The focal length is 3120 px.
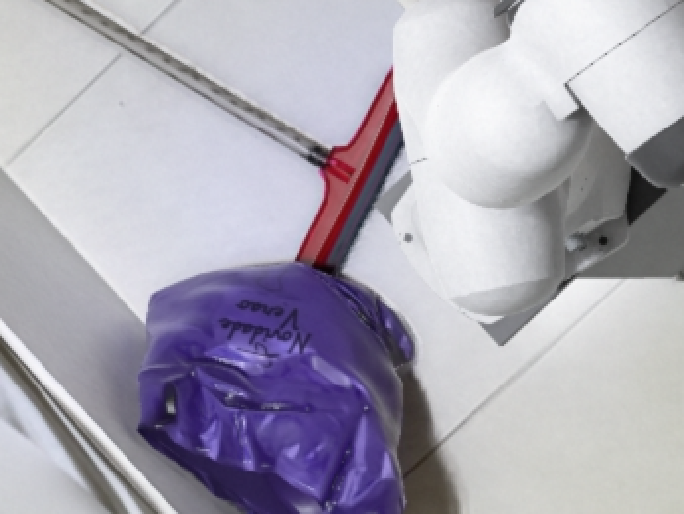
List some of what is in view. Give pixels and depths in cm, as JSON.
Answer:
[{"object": "purple plastic bag", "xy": [291, 402], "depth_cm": 338.4}, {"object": "floor squeegee", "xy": [346, 184], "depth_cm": 358.1}]

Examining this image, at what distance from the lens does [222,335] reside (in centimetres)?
345.3

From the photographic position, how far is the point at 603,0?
81.46 inches

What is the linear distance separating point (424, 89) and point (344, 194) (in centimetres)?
124.5

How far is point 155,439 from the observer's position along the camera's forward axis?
3.329 metres

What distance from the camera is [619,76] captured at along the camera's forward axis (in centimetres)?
207.5

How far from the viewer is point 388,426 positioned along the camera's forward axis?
3.435 metres

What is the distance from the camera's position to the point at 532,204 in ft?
7.805

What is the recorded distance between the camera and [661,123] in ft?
6.814

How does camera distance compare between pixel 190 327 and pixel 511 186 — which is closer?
pixel 511 186

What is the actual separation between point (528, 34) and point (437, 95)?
16.3 cm

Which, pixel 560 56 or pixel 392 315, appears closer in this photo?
pixel 560 56

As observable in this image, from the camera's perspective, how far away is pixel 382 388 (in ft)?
11.409

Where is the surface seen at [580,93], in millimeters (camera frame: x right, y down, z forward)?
(161, -110, 2110)

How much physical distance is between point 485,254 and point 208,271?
1.260 m

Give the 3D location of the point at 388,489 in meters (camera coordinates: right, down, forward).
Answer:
(0.050, 0.252, 3.378)

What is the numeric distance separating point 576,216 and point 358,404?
80.4 cm
